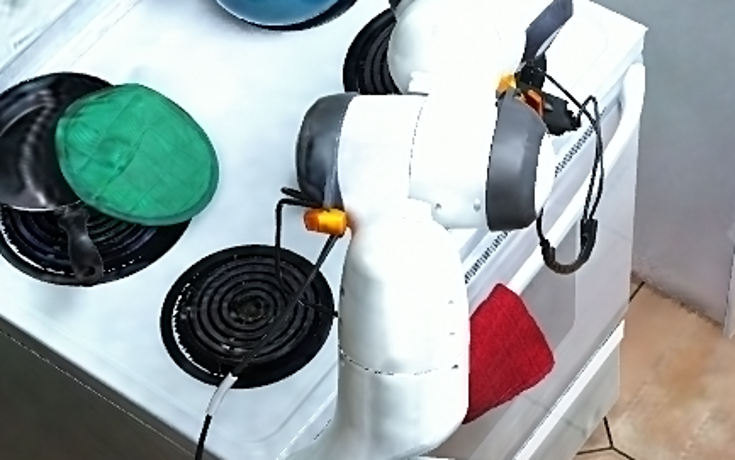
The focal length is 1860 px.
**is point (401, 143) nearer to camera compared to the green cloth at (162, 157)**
Yes

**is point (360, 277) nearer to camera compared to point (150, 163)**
Yes

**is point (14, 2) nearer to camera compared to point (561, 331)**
Yes

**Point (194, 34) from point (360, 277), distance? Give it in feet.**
3 feet

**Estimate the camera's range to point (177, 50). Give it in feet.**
8 feet

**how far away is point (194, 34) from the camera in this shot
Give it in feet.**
8 feet

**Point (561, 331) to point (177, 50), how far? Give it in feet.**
2 feet

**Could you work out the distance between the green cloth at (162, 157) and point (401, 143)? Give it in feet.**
2 feet

